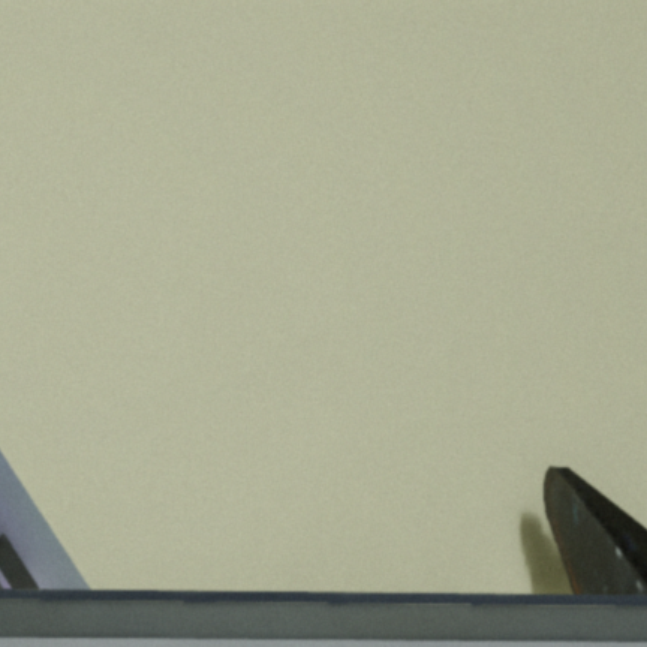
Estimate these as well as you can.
Along the hand's up/down axis, how far is the spot at x=361, y=196 from the gripper's pointing line?
Nudge it 1.6 centimetres up.
If I wanted my jaws lined up with the spot at x=361, y=196, how far would I slide sideways?
For the spot at x=361, y=196: 3.3 centimetres right.
Estimate the straight-line distance from the gripper tips to the spot at x=247, y=384.
I estimate 2.3 centimetres.
